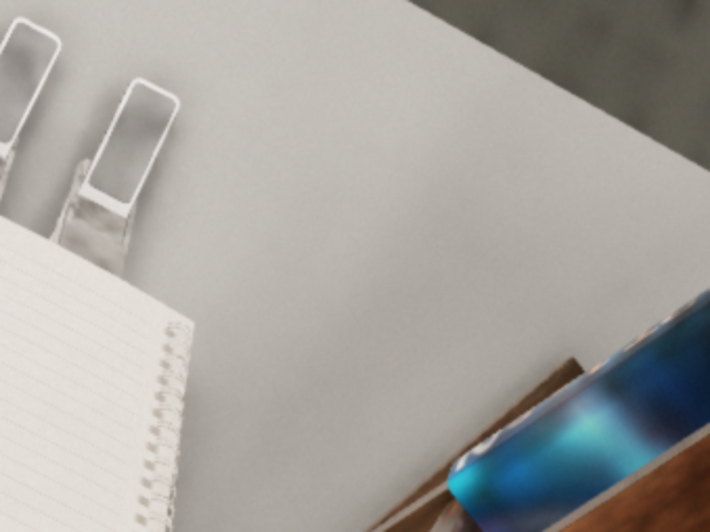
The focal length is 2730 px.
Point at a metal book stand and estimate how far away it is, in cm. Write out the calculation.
Pixel: (141, 126)
Endpoints: (83, 159), (144, 183)
Span in pixels = sqrt((144 - 83)**2 + (183 - 159)**2) = 66 px
Actual span ~ 2.3 cm
Depth = focal length * actual span / span in pixels = 2730 * 2.3 / 66 = 95.1 cm
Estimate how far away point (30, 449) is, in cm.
77.3
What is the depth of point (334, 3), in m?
0.95
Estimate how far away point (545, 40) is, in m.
1.93
